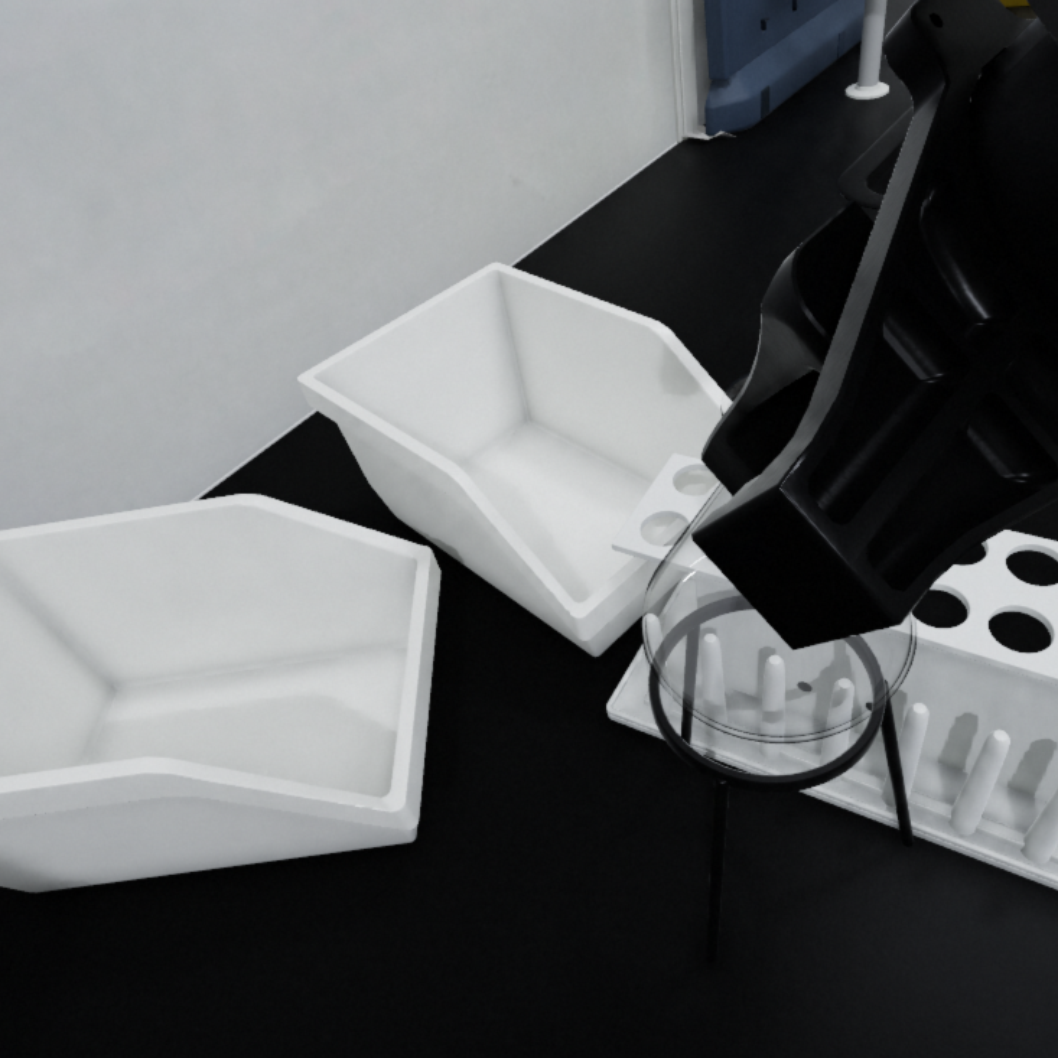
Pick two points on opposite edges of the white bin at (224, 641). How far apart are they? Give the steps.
Actual size ≈ 17.3 cm
Edges: (127, 511), (176, 872)
Size in pixels = √((176 − 127)² + (872 − 511)²) = 364 px
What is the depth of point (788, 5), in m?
0.938
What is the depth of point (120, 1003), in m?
0.347
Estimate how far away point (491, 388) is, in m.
0.555
